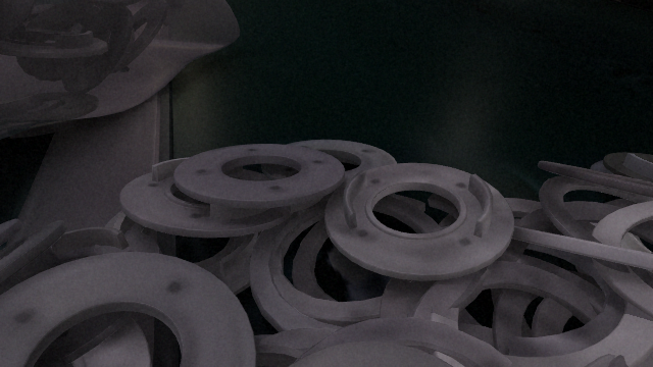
relative depth the disc seen at [213, 164] wrt the ring seen at [582, 172] (cm) ... 2.8
the point at [279, 353] camera depth (cm) ... 7.5
the point at [445, 310] depth (cm) ... 7.9
measured depth of the point at [256, 229] (cm) ... 9.4
farther item, the point at [504, 259] vs the point at [394, 134] ... point at [394, 134]
measured distance the disc seen at [213, 164] to the ring seen at [582, 172] (cm) ... 8.9
